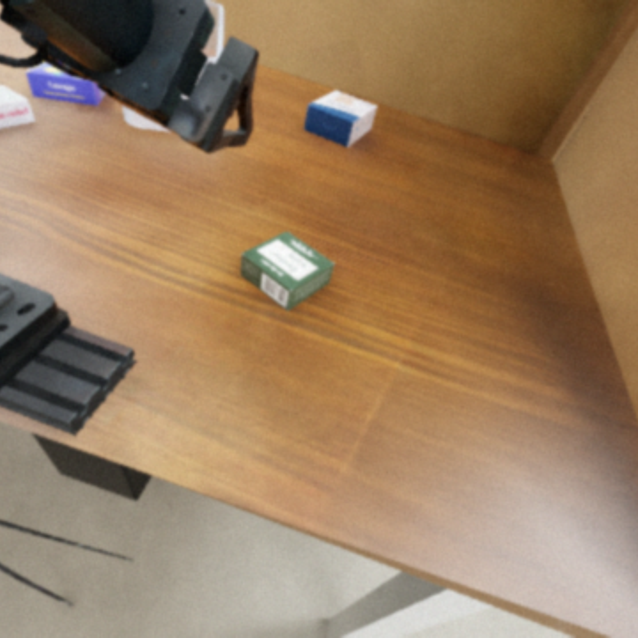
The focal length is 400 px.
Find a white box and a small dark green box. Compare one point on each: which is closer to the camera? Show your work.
White box: at (15, 108), depth ≈ 46.1 cm
Small dark green box: at (275, 261), depth ≈ 35.4 cm
Depths: 35.4 < 46.1
Closer: small dark green box
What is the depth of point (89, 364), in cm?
25.9
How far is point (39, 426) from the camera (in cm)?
24.3
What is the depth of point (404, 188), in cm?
56.1
